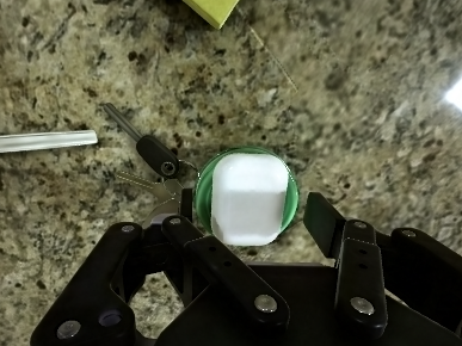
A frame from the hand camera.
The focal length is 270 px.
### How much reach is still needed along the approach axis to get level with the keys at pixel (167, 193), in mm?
23

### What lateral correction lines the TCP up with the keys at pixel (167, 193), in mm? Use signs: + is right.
-53

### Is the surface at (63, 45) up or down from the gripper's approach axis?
up

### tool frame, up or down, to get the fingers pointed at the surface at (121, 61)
up

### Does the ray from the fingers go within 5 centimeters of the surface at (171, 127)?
No

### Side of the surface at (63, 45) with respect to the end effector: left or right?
left

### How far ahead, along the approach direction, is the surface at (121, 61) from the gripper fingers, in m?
0.030

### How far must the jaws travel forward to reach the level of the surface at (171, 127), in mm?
28

